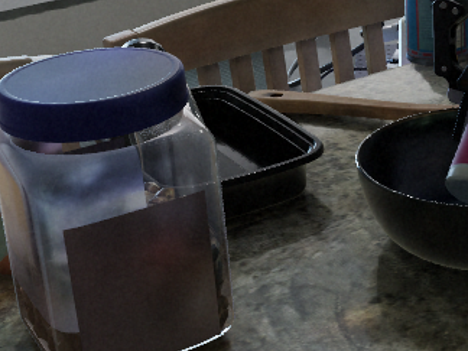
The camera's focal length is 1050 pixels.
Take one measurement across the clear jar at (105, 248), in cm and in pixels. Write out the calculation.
Real size ≈ 13.8 cm
Edges: (8, 259), (226, 235)
Size in the image = sqrt((226 - 8)^2 + (259 - 235)^2) = 219 px
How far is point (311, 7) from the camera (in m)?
1.24
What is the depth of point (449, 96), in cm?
79.7
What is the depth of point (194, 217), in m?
0.62
